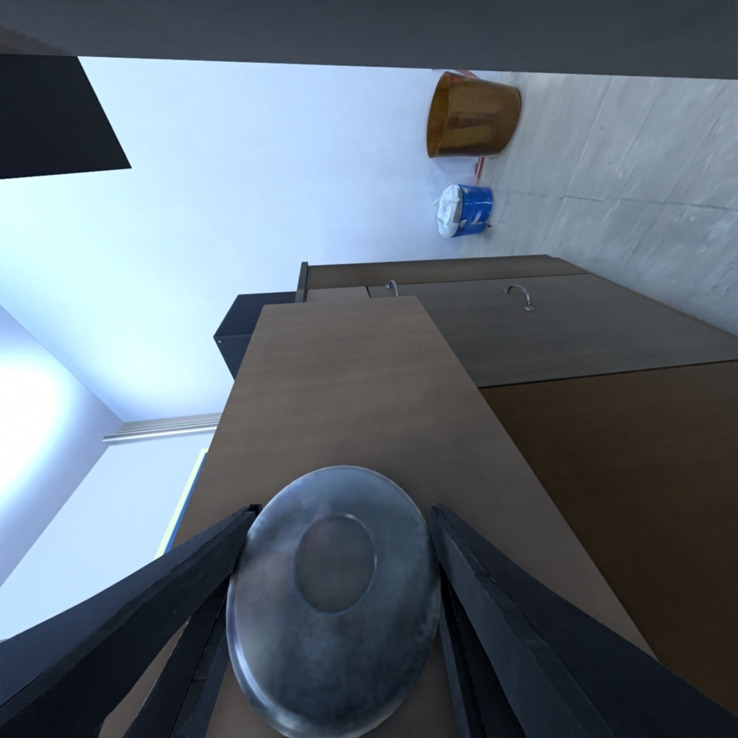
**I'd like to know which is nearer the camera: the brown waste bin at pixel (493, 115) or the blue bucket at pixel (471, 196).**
the brown waste bin

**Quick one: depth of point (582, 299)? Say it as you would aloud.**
sixty centimetres

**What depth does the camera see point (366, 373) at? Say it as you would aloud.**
seventeen centimetres

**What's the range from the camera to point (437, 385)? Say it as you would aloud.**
sixteen centimetres

